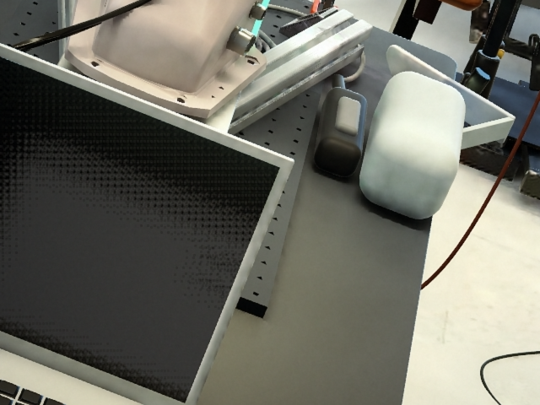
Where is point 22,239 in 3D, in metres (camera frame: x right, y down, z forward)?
(-0.176, 0.026, 1.380)

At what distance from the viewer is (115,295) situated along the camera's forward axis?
1.385 metres

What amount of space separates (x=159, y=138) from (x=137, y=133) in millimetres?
16

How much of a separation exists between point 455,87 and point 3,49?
703 mm

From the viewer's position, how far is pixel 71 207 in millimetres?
1372

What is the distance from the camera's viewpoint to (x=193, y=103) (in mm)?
1687

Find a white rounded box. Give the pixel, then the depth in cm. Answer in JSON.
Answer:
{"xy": [423, 146], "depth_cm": 176.2}

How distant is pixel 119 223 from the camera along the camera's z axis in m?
1.372

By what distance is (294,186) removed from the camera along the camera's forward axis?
5.756 feet

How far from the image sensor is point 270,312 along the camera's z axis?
1.591 meters

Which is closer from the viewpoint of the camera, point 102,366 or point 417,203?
point 102,366

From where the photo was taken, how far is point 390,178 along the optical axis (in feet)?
5.805

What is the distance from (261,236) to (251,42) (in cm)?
40.5

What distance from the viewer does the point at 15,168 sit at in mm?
1368

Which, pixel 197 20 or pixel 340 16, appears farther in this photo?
pixel 340 16

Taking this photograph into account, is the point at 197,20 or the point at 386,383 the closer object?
the point at 386,383

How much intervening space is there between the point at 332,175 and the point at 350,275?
0.166m

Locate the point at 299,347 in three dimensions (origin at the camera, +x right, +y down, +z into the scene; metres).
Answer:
(0.024, 0.116, 1.564)
